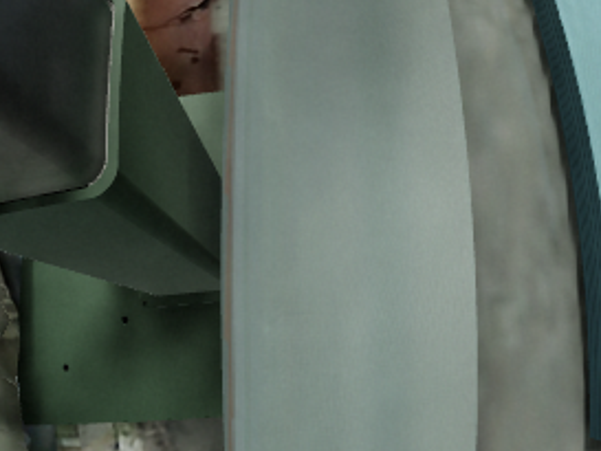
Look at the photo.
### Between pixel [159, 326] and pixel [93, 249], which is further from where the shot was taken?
Pixel [159, 326]

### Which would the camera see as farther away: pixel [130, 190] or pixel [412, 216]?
Pixel [130, 190]

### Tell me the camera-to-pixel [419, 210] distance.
131 millimeters

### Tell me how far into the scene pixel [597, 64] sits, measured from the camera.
134 millimeters

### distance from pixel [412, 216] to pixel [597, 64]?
77 millimeters

